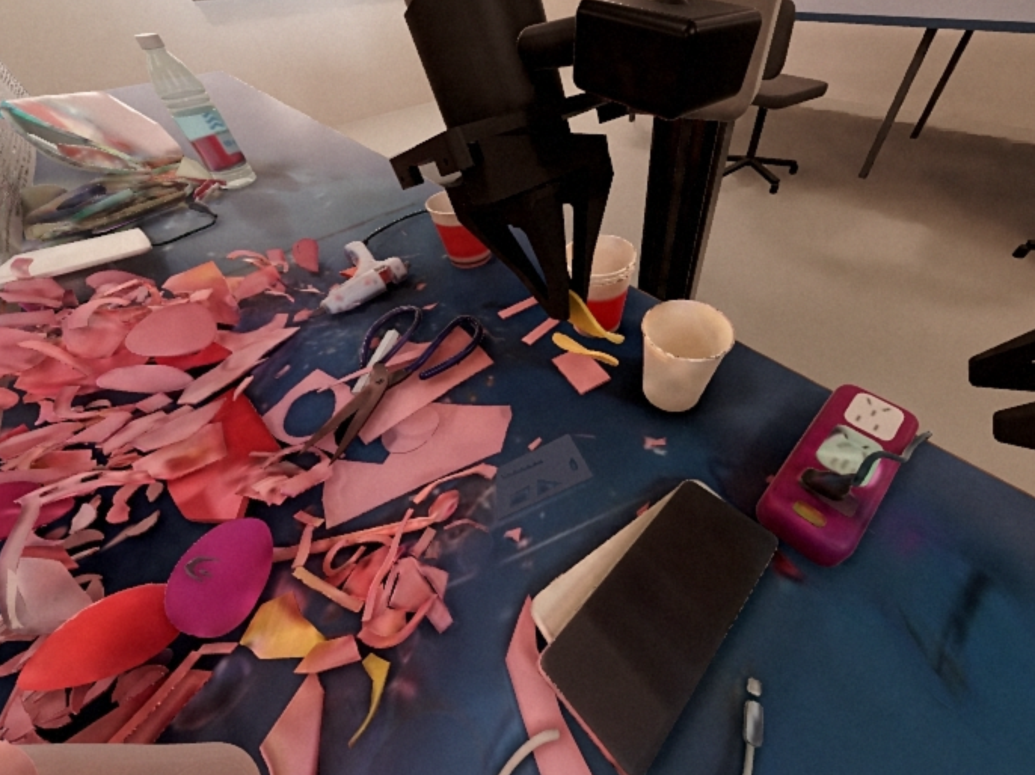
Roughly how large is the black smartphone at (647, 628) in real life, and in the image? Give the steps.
Actual span ≈ 15.3 cm
Opposite edges: (583, 727), (729, 505)
Apparent span = √((729 - 583)² + (727 - 505)²) = 266 px
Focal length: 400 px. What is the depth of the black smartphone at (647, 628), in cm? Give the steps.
Distance = focal length · actual span / apparent span = 400 · 15.3 / 266 = 23.0 cm
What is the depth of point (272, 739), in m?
0.219
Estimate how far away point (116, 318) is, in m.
0.393
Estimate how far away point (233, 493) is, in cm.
31.4
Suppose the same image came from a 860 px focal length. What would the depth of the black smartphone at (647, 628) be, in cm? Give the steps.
Distance = focal length · actual span / apparent span = 860 · 15.3 / 266 = 49.5 cm
